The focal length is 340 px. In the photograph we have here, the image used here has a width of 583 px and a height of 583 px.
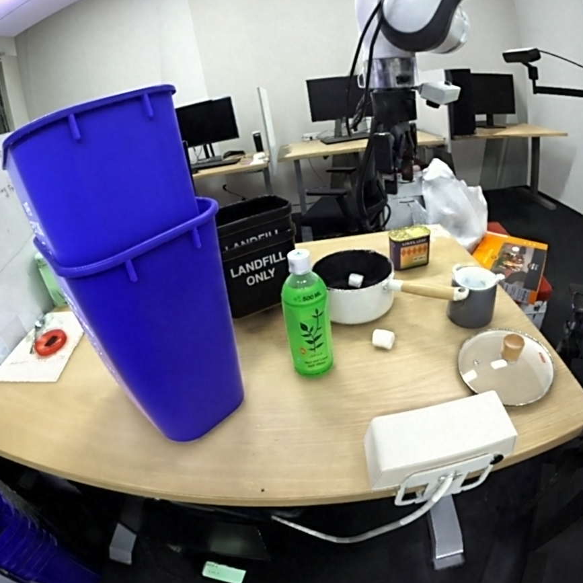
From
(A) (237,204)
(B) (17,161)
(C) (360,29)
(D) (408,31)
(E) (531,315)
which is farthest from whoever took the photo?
(E) (531,315)

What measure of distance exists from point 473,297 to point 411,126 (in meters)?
0.31

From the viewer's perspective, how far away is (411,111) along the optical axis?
1.471 ft

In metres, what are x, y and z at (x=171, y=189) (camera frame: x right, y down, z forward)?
(-0.120, -0.101, 0.311)

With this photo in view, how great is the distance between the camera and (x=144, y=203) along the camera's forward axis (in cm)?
29.3

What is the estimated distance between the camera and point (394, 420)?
37.5cm

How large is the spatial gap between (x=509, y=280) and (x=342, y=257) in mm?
564

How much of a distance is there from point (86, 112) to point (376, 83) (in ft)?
1.33

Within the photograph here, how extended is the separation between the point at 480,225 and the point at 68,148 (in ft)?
3.95

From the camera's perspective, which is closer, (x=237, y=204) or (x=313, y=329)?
(x=313, y=329)

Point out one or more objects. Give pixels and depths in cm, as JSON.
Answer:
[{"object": "black landfill bin", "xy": [276, 219], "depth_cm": 61.0}, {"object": "white saucepan", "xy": [374, 268], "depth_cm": 71.2}, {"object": "green tea bottle", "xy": [306, 317], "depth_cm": 46.3}, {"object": "blue recycling bin", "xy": [174, 319], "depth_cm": 34.7}, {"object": "glass lid", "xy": [514, 366], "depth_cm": 42.6}, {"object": "white box", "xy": [441, 443], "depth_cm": 33.2}]

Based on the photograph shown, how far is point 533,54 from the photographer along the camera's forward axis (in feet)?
1.57

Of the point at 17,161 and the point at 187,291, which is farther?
the point at 187,291

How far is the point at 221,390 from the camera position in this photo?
1.464ft

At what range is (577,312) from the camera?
0.49 metres

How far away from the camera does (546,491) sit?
16.40 inches

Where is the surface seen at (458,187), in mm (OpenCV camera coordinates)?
(596, -345, 1051)

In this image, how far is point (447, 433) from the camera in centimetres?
34.1
